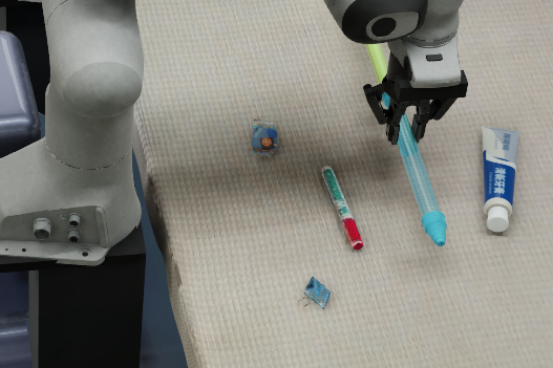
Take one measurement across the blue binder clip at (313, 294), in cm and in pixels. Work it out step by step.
True size ≈ 3.6 cm
Edge pixels: (304, 289), (327, 302)
Size in the image = √((327 − 304)² + (302 − 289)²) = 26 px
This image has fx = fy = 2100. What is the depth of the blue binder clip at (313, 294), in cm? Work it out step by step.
Distance = focal length × true size ÷ size in the image = 2100 × 3.6 ÷ 26 = 290.8 cm
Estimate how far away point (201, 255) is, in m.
2.754
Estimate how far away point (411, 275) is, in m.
2.769
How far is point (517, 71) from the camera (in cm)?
305.5
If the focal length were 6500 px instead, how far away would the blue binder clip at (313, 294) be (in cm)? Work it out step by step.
Distance = focal length × true size ÷ size in the image = 6500 × 3.6 ÷ 26 = 900.0 cm
